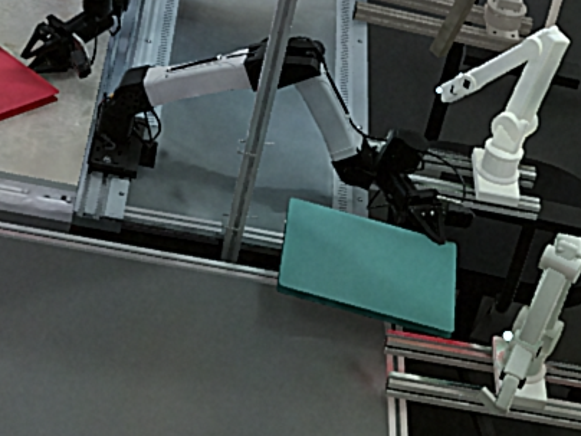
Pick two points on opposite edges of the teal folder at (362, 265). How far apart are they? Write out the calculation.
Real size ~ 31.2 cm
Edges: (282, 244), (454, 291)
Size in pixels = sqrt((454 - 282)**2 + (291 - 244)**2) = 178 px
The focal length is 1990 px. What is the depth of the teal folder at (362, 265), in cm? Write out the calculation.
Depth = focal length * real size / size in pixels = 1990 * 31.2 / 178 = 348.8 cm
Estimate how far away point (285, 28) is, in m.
3.294
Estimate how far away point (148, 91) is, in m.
3.610
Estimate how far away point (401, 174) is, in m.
3.616
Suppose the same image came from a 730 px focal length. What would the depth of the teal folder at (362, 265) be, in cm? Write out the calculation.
Depth = focal length * real size / size in pixels = 730 * 31.2 / 178 = 128.0 cm
